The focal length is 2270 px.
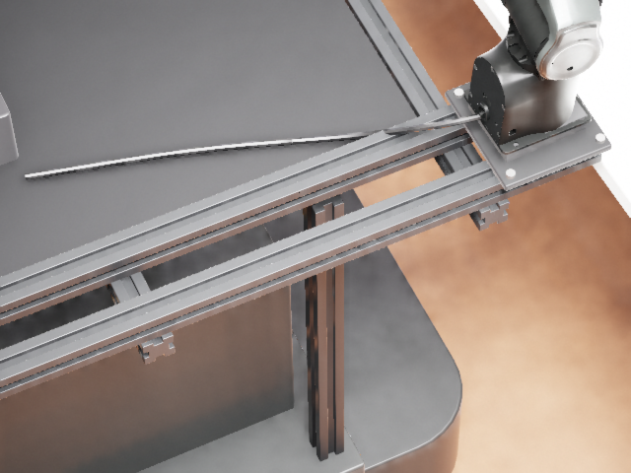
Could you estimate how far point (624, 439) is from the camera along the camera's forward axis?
2846 mm

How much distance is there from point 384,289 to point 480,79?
0.718 meters

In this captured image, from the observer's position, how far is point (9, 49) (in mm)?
2216

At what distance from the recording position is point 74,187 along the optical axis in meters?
2.122

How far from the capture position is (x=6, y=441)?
93.22 inches

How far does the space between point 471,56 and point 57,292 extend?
1.267 m

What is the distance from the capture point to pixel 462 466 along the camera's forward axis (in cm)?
282.6

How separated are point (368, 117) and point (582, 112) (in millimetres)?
207

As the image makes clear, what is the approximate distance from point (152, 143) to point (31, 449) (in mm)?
428

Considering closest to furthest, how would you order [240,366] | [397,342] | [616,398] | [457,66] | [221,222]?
[221,222]
[240,366]
[397,342]
[616,398]
[457,66]

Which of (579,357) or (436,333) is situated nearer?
(436,333)

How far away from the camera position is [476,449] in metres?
2.839

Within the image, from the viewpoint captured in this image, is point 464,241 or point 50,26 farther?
point 464,241

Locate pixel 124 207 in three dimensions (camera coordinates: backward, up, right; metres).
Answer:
(-2.109, 0.027, -0.177)

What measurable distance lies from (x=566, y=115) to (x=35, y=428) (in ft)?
2.208

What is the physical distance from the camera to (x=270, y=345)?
245.3 centimetres

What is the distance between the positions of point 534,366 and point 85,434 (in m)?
0.715

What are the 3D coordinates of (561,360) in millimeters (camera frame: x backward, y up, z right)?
(-2912, -159, 315)

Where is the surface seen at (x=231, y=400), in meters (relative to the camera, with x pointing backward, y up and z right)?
(-2.509, -0.181, -0.093)

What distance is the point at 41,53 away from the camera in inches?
87.13

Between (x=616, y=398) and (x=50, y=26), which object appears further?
(x=616, y=398)

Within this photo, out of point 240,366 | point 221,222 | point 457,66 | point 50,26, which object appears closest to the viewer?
point 221,222

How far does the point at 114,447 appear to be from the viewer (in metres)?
2.477
